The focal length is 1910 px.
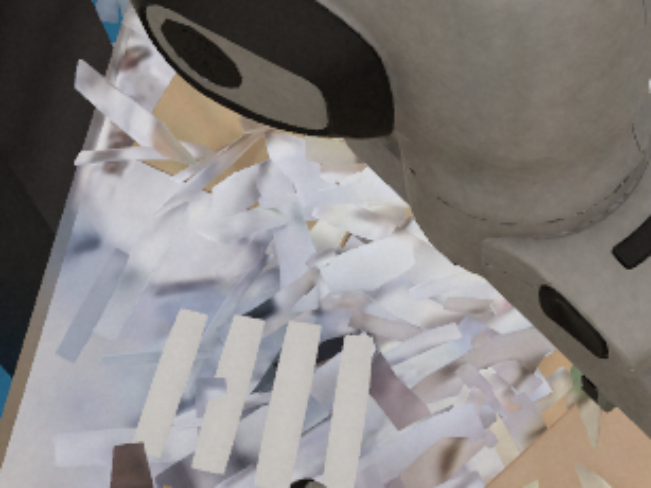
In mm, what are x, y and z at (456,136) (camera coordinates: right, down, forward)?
(41, -33, 592)

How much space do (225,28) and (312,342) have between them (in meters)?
0.368

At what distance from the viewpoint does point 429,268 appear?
96.3 centimetres

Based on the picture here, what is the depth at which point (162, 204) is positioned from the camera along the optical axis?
3.288 feet

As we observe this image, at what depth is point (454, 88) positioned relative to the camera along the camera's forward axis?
0.568 meters

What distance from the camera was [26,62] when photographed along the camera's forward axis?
114.0 cm

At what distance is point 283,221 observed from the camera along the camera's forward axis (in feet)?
3.183

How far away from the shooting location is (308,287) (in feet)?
3.150

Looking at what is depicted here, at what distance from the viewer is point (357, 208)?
98.0 cm

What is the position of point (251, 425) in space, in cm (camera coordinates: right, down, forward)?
(-3.6, 8.8, 93.5)

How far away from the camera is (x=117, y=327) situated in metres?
0.968

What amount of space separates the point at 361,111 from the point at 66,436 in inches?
15.44
